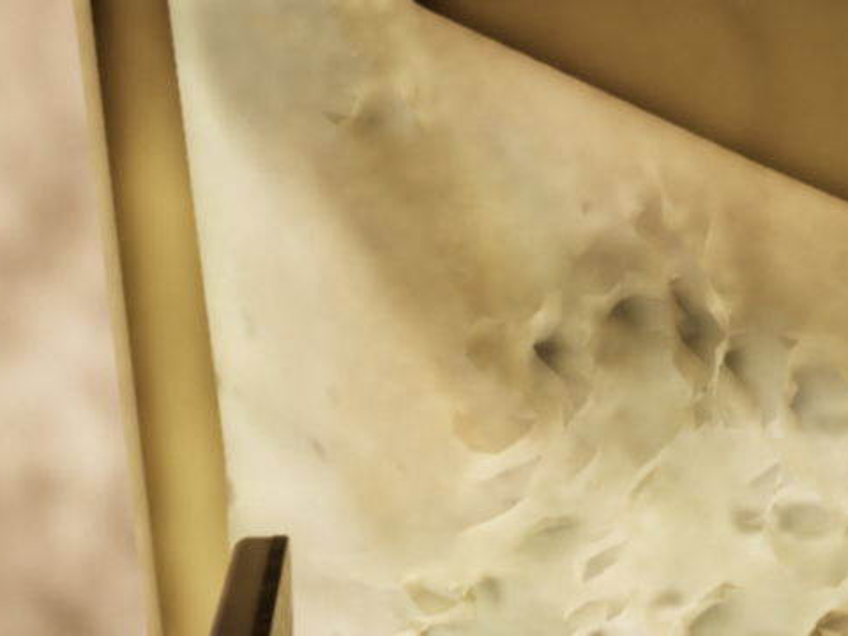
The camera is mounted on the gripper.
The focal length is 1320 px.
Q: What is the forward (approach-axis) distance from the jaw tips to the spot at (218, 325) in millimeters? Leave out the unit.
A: 21
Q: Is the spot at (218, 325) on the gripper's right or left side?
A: left
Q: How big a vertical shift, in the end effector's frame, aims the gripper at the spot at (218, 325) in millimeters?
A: 26 up
